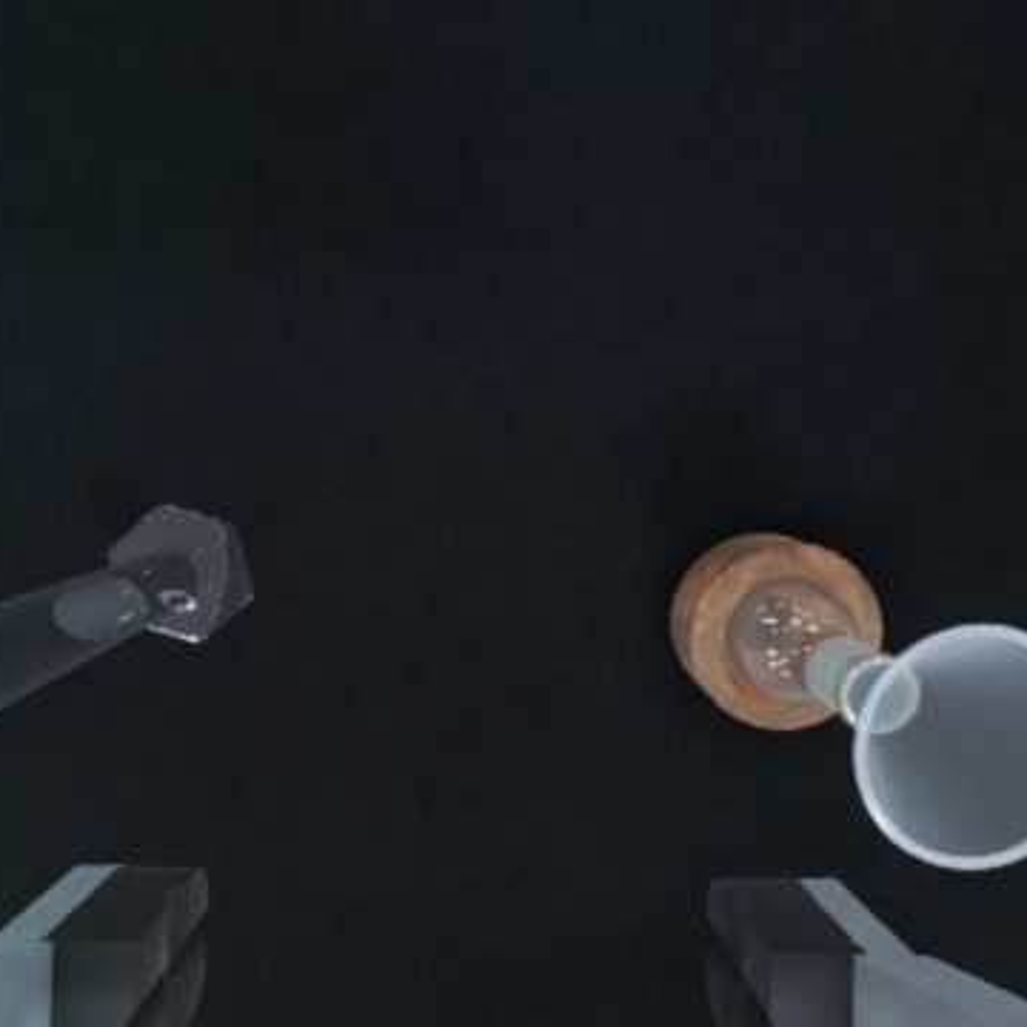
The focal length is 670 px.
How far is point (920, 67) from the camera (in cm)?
27.9
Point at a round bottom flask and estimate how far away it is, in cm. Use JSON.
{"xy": [788, 643], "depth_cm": 24.7}
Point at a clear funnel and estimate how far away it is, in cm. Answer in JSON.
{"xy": [1002, 748], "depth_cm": 18.8}
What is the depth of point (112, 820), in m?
0.311
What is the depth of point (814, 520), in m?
0.298
